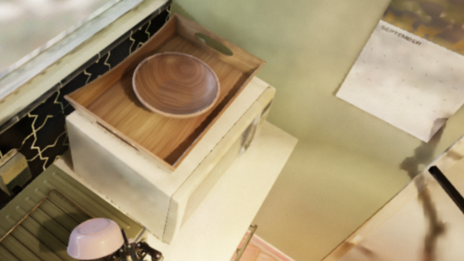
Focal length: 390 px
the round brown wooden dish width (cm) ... 25.2
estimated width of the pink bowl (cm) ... 10.9
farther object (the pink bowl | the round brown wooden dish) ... round brown wooden dish
